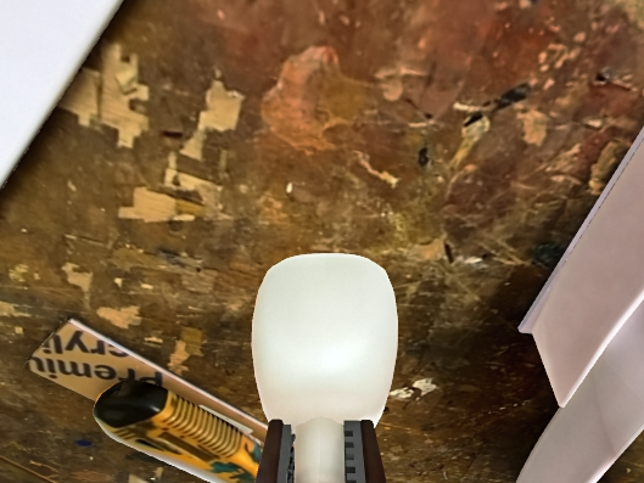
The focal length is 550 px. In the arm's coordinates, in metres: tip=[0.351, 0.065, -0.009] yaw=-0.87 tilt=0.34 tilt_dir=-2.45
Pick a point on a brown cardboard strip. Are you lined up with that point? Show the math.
Brown cardboard strip: at (63, 363)
Going straight down, the gripper lands at: (323, 278)
Gap right in the picture: about -0.133 m
Gap up in the picture: about -0.094 m
Picture right, in the arm's axes = (cos(yaw), sin(yaw)) = (cos(-0.87), sin(-0.87)) = (0.645, -0.764)
Picture up, in the arm's axes = (-sin(yaw), cos(yaw)) = (0.764, 0.645)
Move = gap right * picture right + gap up * picture up = -0.133 * (0.645, -0.764) + (-0.094) * (0.764, 0.645) = (-0.158, 0.041) m
Goal = tip + move = (0.351, 0.065) + (-0.158, 0.041) = (0.193, 0.106) m
Distance to move = sqrt((-0.158)^2 + 0.041^2) = 0.163 m
Lined up (within 0.02 m)? 0.163 >= 0.02, so no
